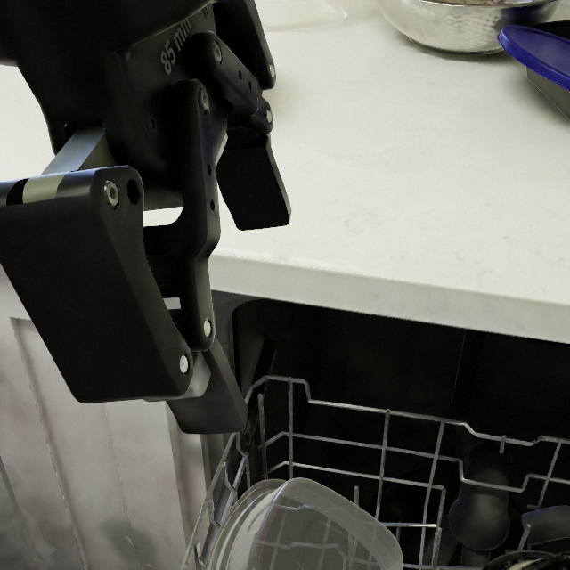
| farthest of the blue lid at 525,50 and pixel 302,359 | Pixel 302,359. |
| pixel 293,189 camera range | 68.6 centimetres. |
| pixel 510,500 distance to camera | 131.2 centimetres. |
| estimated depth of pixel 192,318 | 19.6 centimetres. |
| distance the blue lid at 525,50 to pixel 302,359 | 66.2 centimetres. |
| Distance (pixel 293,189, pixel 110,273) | 53.4 centimetres. |
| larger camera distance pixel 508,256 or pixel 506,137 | Pixel 506,137. |
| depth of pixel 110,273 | 16.0 centimetres. |
